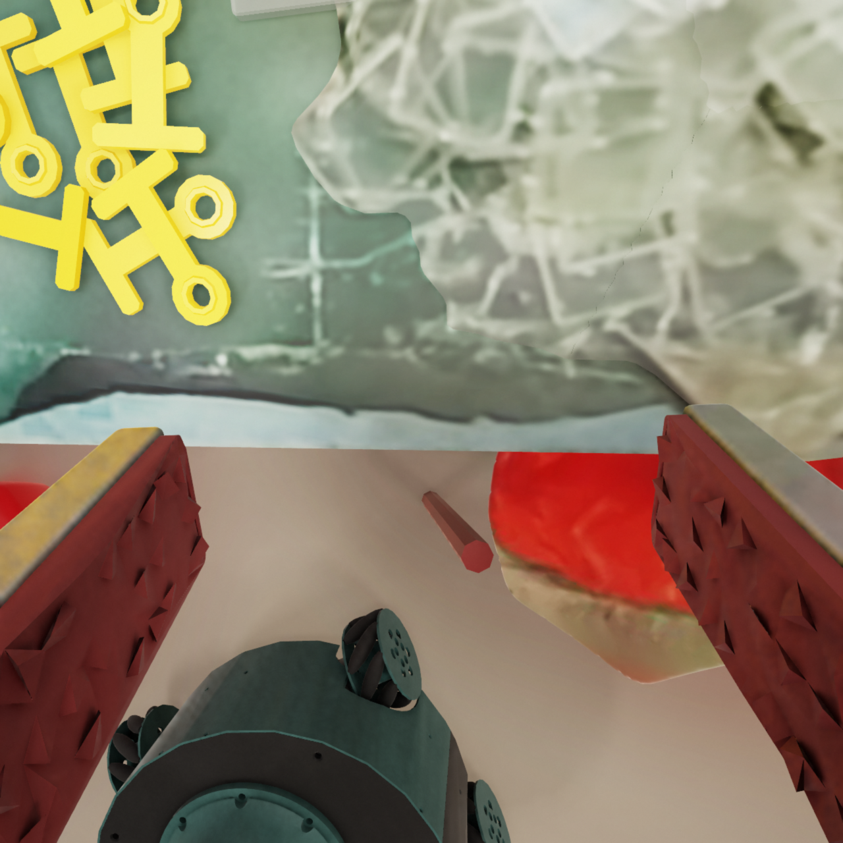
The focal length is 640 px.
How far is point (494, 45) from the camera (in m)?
0.183
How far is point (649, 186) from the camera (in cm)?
19.4
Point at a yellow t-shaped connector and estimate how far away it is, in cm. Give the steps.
Pixel: (145, 54)
Endpoints: (148, 15), (148, 150)
Span in the image = 150 - 15 = 135 px
True span ≈ 4.0 cm
Depth = focal length × true span / span in the image = 640 × 4.0 / 135 = 19.0 cm
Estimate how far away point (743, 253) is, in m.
0.198
